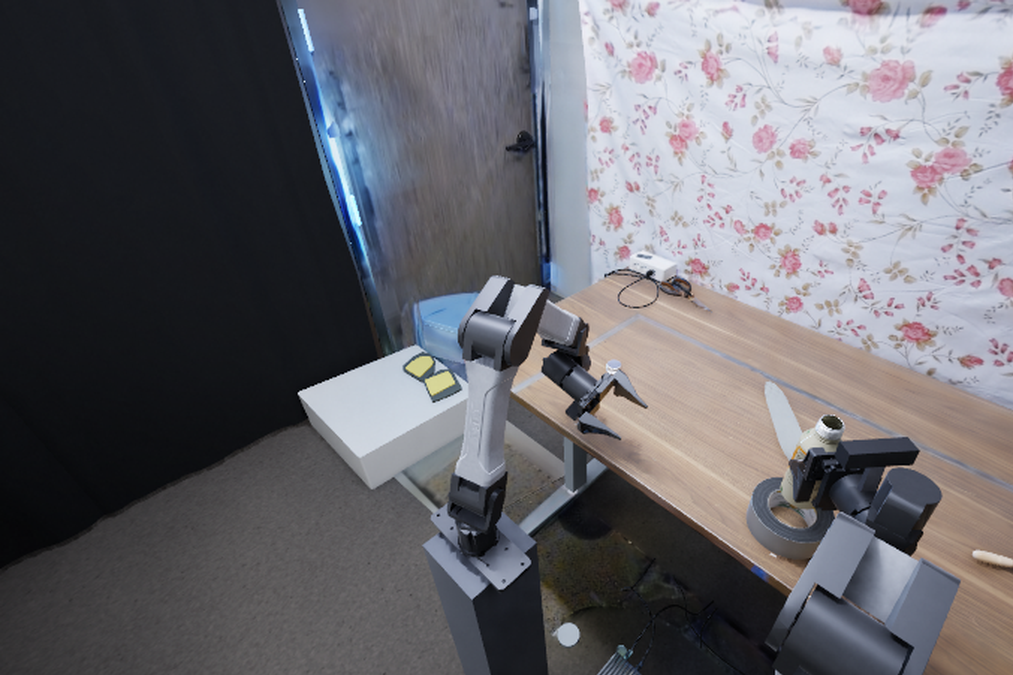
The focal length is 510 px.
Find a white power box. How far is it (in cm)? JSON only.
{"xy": [662, 273], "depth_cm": 159.1}
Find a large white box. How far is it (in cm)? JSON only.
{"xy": [424, 418], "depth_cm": 210.6}
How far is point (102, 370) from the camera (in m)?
1.74
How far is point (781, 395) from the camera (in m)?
1.17
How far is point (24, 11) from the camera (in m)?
1.30
